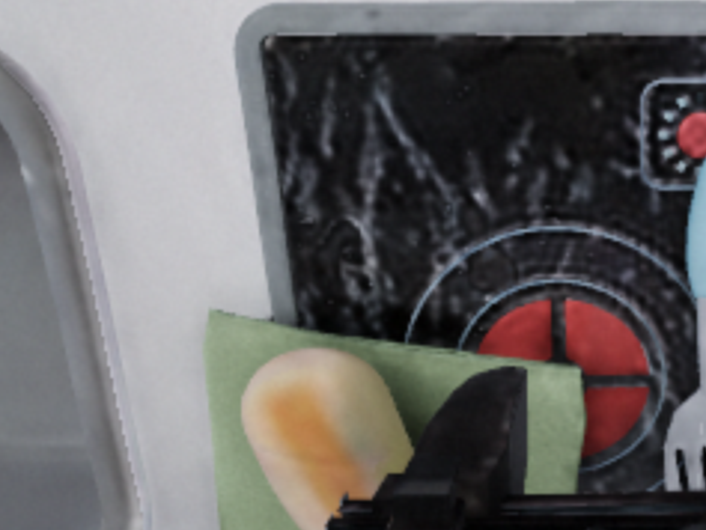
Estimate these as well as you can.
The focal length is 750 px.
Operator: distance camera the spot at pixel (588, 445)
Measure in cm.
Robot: 21.6 cm
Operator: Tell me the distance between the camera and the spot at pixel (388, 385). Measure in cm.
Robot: 22.4 cm
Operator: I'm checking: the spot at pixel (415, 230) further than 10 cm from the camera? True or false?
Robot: true
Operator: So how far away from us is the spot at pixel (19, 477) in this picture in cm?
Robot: 35.0 cm
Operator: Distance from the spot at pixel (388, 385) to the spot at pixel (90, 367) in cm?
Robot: 8.9 cm
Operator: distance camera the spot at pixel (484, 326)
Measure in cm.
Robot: 21.6 cm
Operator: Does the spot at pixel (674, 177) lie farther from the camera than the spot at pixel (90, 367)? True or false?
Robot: false
